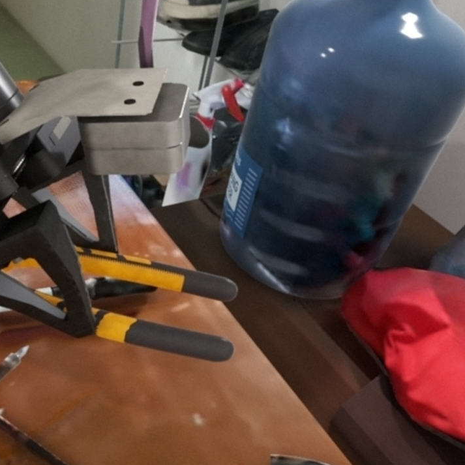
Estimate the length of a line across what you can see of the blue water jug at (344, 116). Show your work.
Physical span: about 26.5 cm
Edges: (259, 69), (433, 165)
Span in the image = sqrt((433 - 259)^2 + (165 - 69)^2) = 199 px
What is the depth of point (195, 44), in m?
1.23
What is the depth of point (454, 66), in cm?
63.5
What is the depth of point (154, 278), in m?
0.32
